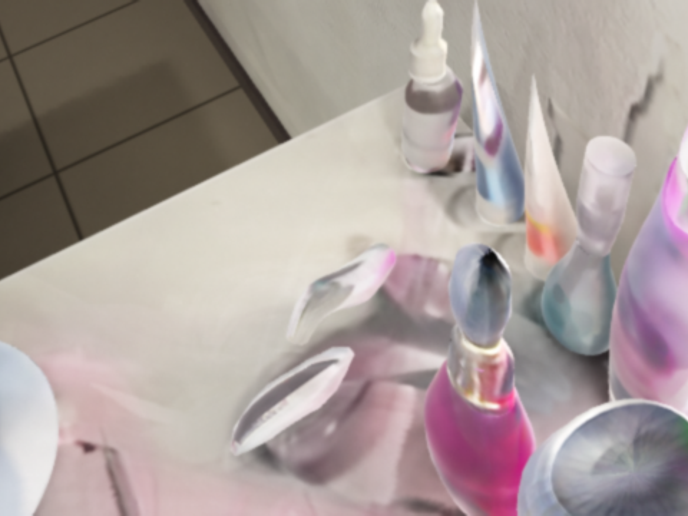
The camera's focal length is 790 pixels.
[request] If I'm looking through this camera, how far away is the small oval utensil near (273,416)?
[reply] It's about 337mm away.
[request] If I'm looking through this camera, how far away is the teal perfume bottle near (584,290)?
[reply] It's about 354mm away.
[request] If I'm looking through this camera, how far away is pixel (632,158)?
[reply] It's about 296mm away.
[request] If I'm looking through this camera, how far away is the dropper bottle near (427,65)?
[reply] It's about 406mm away.
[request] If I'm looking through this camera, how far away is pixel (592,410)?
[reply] It's about 196mm away.
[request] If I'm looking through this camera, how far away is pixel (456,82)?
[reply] It's about 424mm away.
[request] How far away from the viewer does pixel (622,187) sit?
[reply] 298mm, roughly.
